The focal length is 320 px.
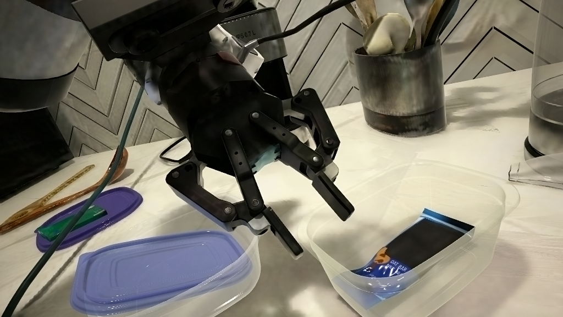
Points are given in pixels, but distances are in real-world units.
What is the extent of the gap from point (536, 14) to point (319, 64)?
444mm

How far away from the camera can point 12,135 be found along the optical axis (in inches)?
34.24

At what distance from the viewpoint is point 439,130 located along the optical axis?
0.520 metres

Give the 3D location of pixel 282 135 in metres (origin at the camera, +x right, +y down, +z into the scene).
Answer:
(0.001, -0.017, 0.241)

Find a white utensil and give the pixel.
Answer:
[386, 40]

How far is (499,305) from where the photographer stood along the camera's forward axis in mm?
229

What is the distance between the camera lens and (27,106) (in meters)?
0.267

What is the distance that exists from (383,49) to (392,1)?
236mm

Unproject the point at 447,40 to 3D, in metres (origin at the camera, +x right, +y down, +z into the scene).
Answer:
(0.359, -0.255, 0.701)

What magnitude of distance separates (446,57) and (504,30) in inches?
4.53

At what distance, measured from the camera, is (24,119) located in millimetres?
905

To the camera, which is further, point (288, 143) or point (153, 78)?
point (153, 78)

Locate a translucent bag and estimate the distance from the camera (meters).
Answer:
(528,169), 0.340 meters

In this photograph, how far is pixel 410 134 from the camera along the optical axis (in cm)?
52.4

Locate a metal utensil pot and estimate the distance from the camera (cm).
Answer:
[403, 93], 49.8 cm

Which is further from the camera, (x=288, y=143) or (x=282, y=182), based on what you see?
(x=282, y=182)

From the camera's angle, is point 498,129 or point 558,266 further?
point 498,129

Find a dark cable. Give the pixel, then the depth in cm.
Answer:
[55,245], 42.4 cm

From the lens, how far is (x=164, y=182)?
0.642 m

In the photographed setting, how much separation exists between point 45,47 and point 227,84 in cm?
14.2

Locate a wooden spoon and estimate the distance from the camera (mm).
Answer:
(93, 187), 711 mm

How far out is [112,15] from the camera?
183 millimetres
